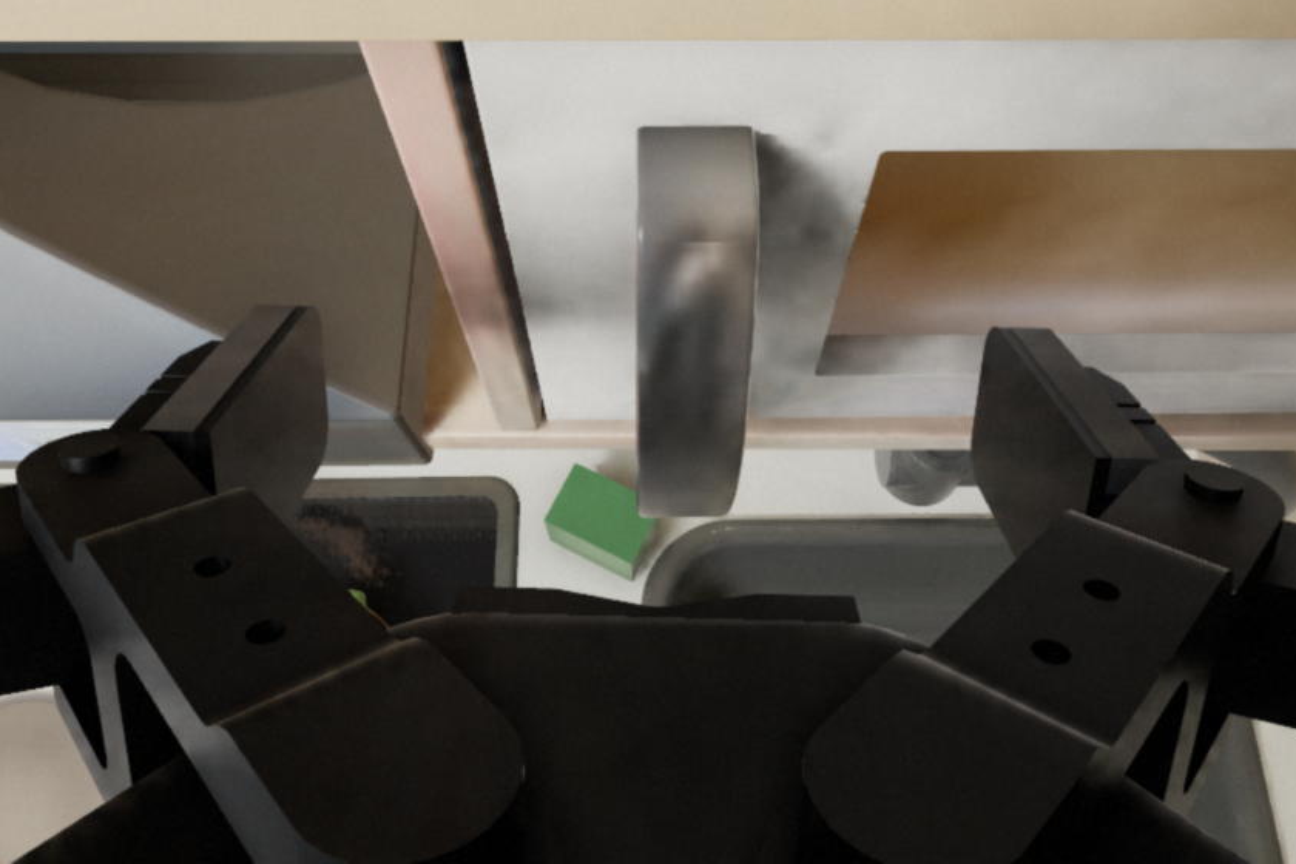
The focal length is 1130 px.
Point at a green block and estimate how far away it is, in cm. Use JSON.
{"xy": [596, 523], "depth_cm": 44.5}
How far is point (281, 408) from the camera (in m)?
0.13
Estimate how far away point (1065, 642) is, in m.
0.07
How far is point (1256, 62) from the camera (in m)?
0.12
